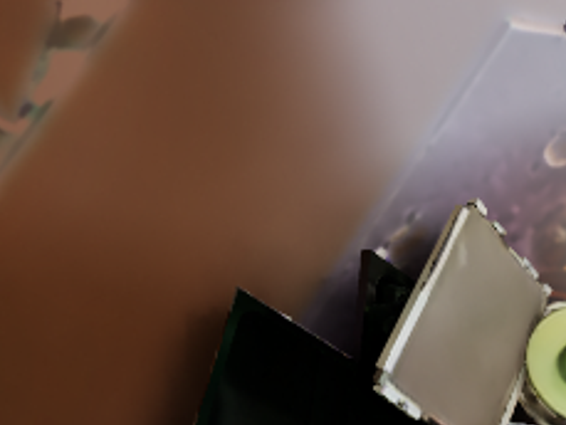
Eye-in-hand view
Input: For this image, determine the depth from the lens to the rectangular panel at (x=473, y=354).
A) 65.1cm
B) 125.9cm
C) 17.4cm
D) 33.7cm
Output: C
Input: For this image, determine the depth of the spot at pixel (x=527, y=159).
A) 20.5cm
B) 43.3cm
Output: A
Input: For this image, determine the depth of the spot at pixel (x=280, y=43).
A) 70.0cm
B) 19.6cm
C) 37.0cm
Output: B
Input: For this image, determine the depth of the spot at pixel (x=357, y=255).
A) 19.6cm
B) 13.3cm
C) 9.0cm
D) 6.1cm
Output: A
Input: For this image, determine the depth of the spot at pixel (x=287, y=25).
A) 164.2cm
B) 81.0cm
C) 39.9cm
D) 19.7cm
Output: D
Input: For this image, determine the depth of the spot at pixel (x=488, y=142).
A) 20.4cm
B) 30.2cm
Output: A
